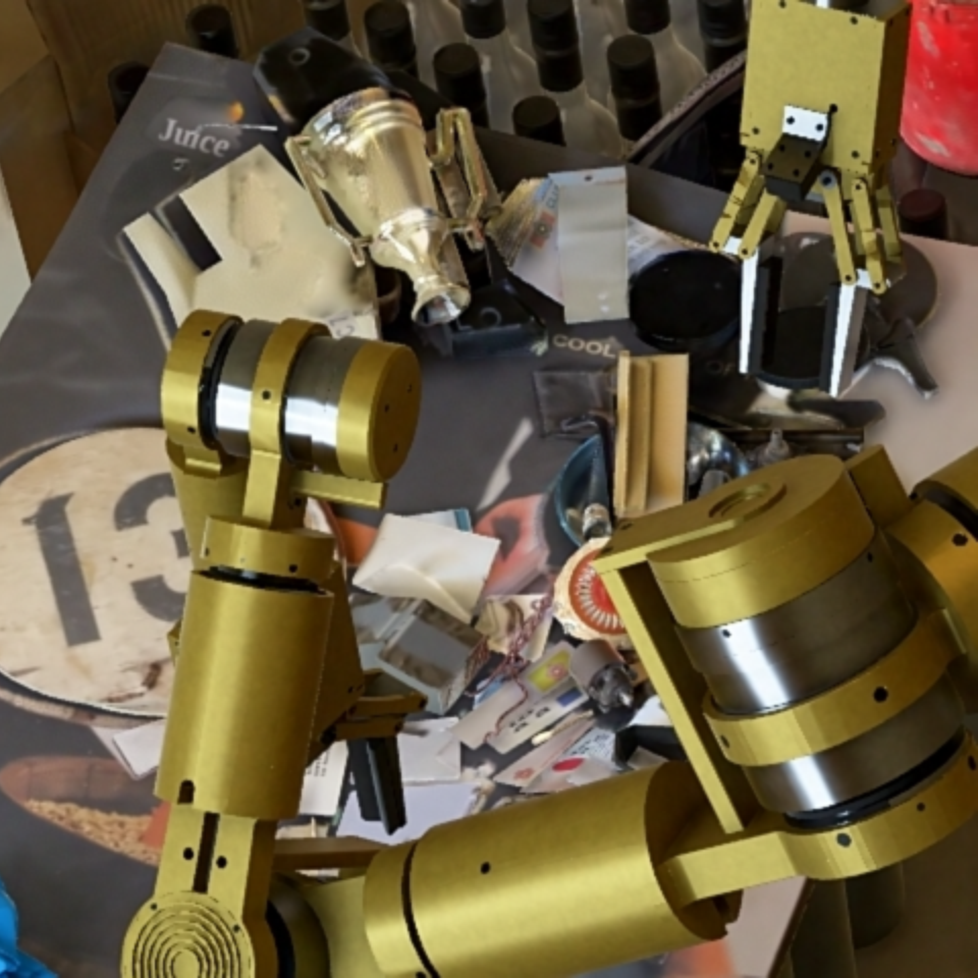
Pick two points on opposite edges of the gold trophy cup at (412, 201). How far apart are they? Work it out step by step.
Actual span ≈ 14.8 cm
Edges: (357, 91), (466, 309)
Span in pixels = sqrt((466 - 357)^2 + (309 - 91)^2) = 244 px
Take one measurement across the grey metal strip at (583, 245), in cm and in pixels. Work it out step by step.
Actual span ≈ 4.2 cm
Edges: (558, 248), (627, 241)
Span in pixels = sqrt((627 - 558)^2 + (248 - 241)^2) = 69 px
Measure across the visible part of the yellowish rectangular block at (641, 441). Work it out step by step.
Actual span ≈ 4.2 cm
Edges: (615, 440), (686, 443)
Span in pixels = sqrt((686 - 615)^2 + (443 - 440)^2) = 71 px
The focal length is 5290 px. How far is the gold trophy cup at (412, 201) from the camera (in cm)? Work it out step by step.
Depth = focal length * actual span / span in pixels = 5290 * 14.8 / 244 = 320.9 cm
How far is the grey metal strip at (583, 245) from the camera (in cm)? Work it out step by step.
Depth = focal length * actual span / span in pixels = 5290 * 4.2 / 69 = 322.0 cm
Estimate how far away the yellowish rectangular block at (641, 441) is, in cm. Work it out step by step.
Depth = focal length * actual span / span in pixels = 5290 * 4.2 / 71 = 312.9 cm
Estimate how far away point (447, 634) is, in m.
3.02
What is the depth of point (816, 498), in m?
2.21
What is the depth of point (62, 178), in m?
3.54
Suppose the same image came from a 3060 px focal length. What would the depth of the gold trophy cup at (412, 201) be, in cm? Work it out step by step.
Depth = focal length * actual span / span in pixels = 3060 * 14.8 / 244 = 185.6 cm
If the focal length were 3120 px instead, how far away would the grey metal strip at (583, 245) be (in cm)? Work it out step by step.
Depth = focal length * actual span / span in pixels = 3120 * 4.2 / 69 = 189.9 cm
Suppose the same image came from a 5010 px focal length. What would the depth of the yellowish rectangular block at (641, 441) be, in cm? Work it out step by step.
Depth = focal length * actual span / span in pixels = 5010 * 4.2 / 71 = 296.4 cm
